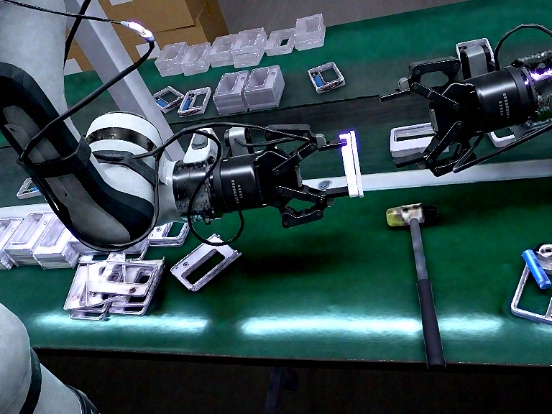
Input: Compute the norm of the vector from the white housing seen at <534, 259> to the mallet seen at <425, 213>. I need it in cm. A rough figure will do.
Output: 17 cm or so.
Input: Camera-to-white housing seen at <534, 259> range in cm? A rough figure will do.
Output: It's roughly 67 cm from the lens.
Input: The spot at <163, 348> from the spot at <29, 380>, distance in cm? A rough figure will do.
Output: approx 32 cm
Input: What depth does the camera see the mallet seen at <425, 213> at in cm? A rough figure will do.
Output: It's 79 cm away.
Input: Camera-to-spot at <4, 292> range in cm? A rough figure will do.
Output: Maybe 96 cm.
